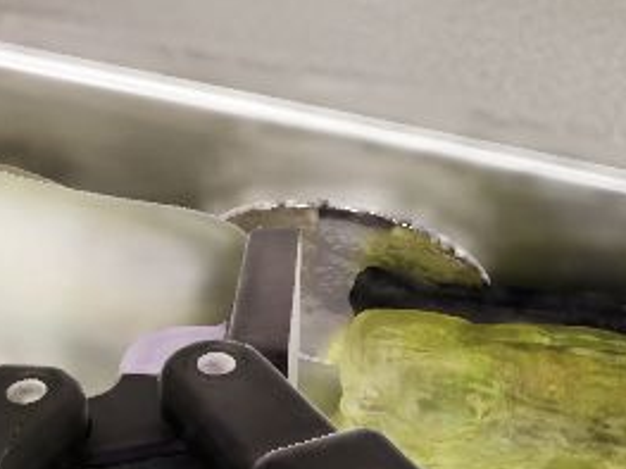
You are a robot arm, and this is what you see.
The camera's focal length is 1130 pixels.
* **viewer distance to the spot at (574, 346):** 0.169 m
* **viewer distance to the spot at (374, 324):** 0.169 m
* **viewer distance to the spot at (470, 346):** 0.169 m
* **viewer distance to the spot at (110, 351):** 0.149 m
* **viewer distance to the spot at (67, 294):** 0.144 m
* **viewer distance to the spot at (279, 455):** 0.094 m
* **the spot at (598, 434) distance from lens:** 0.171 m
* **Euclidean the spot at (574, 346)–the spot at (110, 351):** 0.069 m
